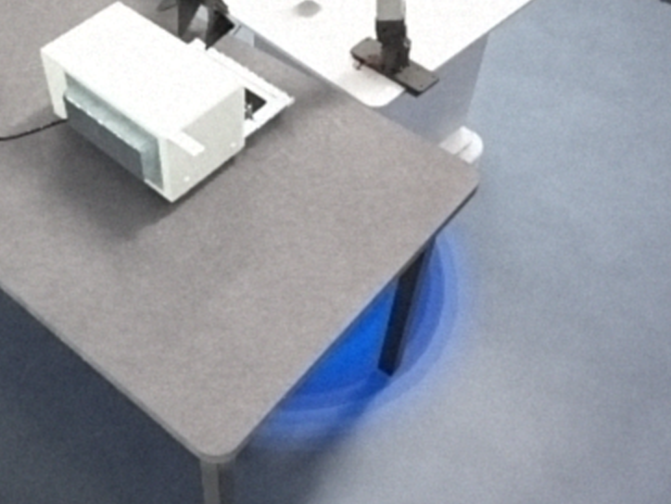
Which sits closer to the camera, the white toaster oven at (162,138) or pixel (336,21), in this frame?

The white toaster oven at (162,138) sits closer.

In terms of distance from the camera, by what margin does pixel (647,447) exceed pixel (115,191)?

The gap is 2.1 ft.

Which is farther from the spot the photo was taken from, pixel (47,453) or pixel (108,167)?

Pixel (47,453).

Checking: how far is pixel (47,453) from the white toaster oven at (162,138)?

About 3.4 ft, straight-line.

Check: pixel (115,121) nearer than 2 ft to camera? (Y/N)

N

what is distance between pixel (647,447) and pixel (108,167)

approx 4.9 ft

